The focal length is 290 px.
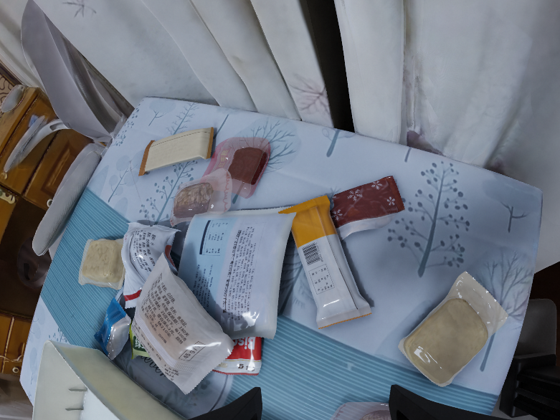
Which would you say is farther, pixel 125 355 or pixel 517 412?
pixel 517 412

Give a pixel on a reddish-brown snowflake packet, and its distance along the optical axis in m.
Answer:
(363, 215), 0.294 m

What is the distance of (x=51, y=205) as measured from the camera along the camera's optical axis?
1.508 feet

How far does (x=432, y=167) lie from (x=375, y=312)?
0.569ft

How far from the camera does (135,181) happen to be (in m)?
0.429

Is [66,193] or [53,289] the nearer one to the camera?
[53,289]

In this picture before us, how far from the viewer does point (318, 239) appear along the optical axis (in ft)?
0.938

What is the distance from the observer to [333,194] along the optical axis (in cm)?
32.2

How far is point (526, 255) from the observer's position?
0.744ft

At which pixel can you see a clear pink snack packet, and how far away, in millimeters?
(243, 162), 353 millimeters

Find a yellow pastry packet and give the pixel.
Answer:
(450,332)

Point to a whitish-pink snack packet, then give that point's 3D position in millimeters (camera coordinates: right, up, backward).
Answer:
[199, 348], at (-74, -124, -237)

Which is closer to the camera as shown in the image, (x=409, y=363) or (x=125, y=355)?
(x=409, y=363)

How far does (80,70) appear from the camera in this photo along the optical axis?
0.429 meters

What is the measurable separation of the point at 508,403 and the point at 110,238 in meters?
0.922

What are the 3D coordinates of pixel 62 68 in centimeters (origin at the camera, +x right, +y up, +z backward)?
(-55.1, 33.1, -52.2)

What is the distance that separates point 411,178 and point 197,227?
252 mm

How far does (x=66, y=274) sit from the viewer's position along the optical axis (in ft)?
1.348

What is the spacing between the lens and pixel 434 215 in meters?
0.277

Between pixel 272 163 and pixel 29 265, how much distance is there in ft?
5.376

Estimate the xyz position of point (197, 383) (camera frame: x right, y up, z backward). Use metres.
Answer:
(-0.086, -0.173, -0.250)
